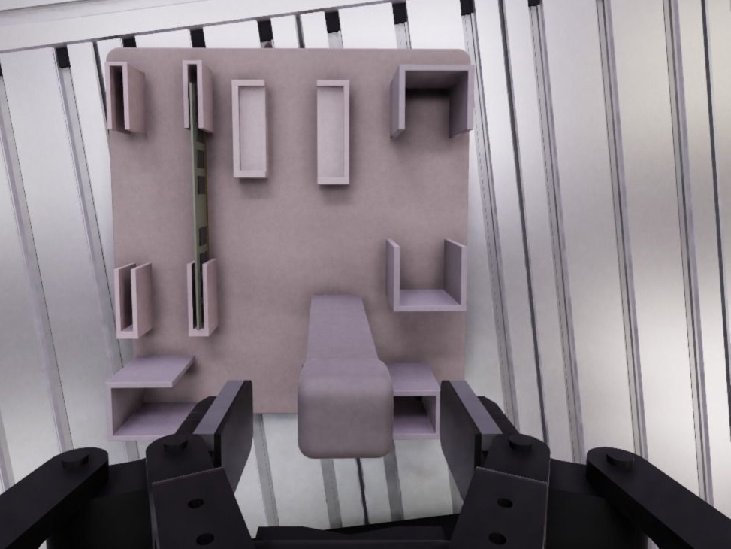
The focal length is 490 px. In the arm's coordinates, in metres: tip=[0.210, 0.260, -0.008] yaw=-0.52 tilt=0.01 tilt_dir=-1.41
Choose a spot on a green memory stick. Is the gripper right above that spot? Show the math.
Green memory stick: at (203, 243)
Going straight down, the gripper lands at: (345, 389)
Error right in the image ≈ -0.078 m
Error up in the image ≈ 0.038 m
Image right, in the arm's axes = (cos(yaw), sin(yaw)) = (cos(-0.52), sin(-0.52)) = (0.868, -0.497)
Image up, in the arm's axes = (-sin(yaw), cos(yaw)) = (0.497, 0.868)
Move = error right × image right + error up × image up = -0.078 × (0.868, -0.497) + 0.038 × (0.497, 0.868) = (-0.049, 0.072) m
Target = tip + move = (0.210, 0.260) + (-0.049, 0.072) = (0.161, 0.332) m
Distance to move = √((-0.049)² + 0.072²) = 0.087 m
Lined up (within 0.02 m)? 0.087 ≥ 0.02, so no
